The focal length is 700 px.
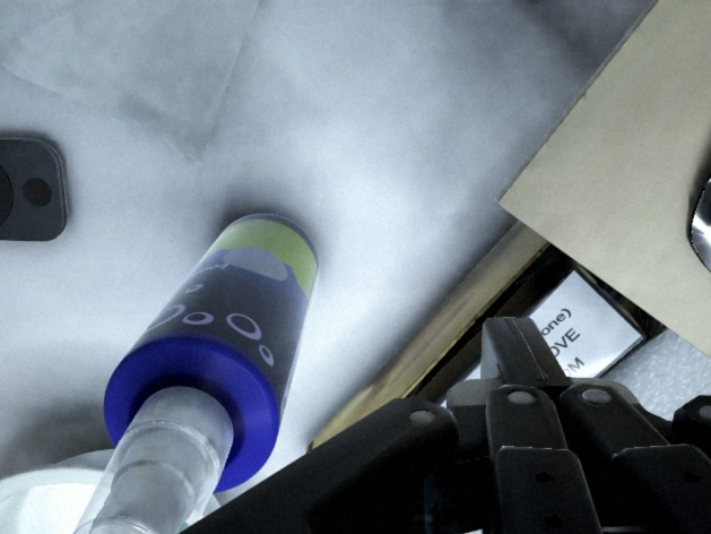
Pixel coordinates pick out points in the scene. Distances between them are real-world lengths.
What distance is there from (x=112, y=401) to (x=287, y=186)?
146mm

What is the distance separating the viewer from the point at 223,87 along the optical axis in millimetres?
303

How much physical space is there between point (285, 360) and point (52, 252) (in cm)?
17.0

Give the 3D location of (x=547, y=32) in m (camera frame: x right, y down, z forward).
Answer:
(0.080, -0.097, 0.293)

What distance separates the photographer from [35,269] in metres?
0.337

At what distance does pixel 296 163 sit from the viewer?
31.5 centimetres

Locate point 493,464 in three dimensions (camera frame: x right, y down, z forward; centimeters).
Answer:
(2.1, 3.0, 10.8)

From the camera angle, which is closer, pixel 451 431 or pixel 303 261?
pixel 451 431

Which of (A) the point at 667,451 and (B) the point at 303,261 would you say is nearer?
(A) the point at 667,451

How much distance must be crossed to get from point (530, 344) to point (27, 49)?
258 mm

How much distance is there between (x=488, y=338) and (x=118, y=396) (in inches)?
4.17

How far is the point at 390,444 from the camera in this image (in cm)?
11.0

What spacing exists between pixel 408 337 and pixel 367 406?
0.129 ft

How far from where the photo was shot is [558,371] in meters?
0.138

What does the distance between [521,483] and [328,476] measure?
28mm

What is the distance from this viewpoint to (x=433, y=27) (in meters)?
0.294

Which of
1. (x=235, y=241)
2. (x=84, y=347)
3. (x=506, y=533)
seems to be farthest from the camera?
(x=84, y=347)

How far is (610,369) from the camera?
292 mm

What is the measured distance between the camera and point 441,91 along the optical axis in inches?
11.90

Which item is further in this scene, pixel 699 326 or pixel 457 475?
pixel 699 326

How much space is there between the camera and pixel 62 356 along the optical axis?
35.1 centimetres

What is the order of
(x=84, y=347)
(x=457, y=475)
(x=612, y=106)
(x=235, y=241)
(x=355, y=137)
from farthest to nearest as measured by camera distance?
(x=84, y=347), (x=355, y=137), (x=235, y=241), (x=612, y=106), (x=457, y=475)

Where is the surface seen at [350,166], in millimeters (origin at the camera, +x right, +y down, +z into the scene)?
(-2, -45, 314)
